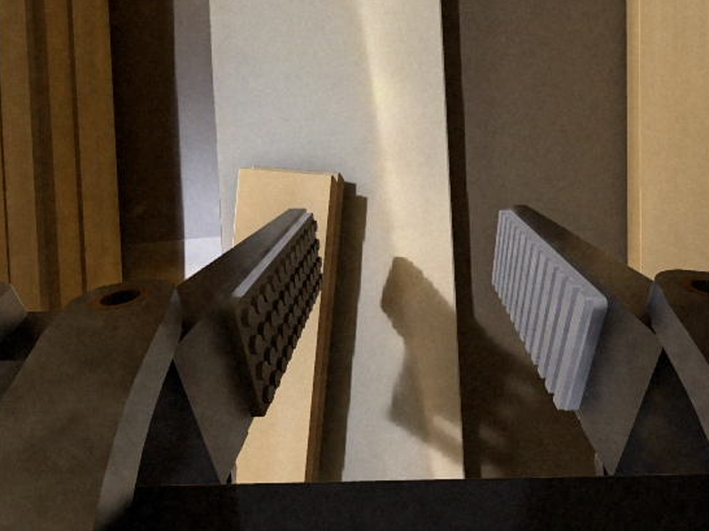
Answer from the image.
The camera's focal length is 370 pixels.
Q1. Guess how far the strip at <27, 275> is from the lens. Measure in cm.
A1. 14.5 cm.

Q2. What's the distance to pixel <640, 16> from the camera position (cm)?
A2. 14.9 cm.

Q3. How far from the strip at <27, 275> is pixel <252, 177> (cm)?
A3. 8.4 cm.

